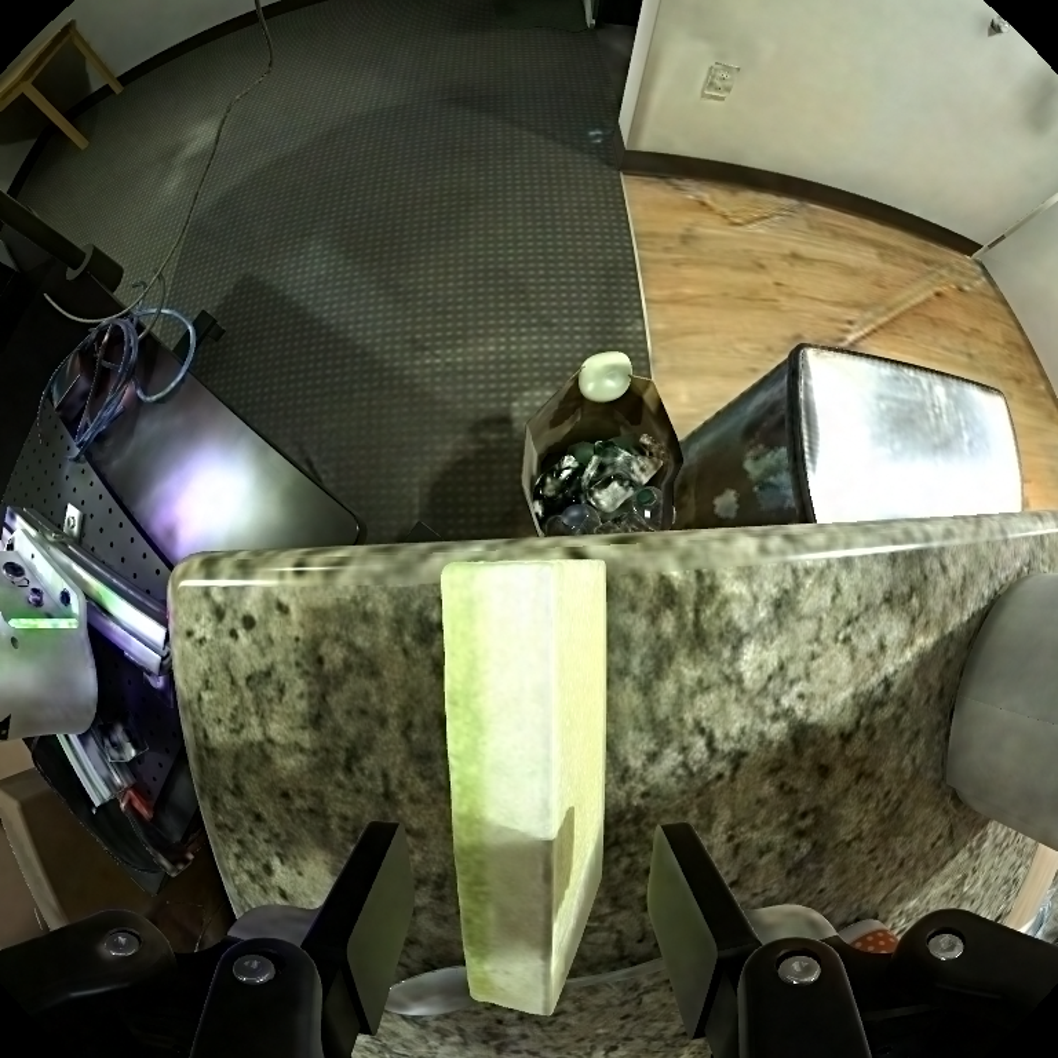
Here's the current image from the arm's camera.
Please report the distance between the lens and the yellow sponge at (506,836). Give it in centimetres.

8.0

How about the white rounded blob at (601,369), does it exceed 4 centimetres across?

yes

Estimate depth: the white rounded blob at (601,369). Give it in centimetres.

74.6

Tell me how far into the scene the crumpled packaging at (605,499) sits, measured from the camera. Give it in centimetres.

77.6

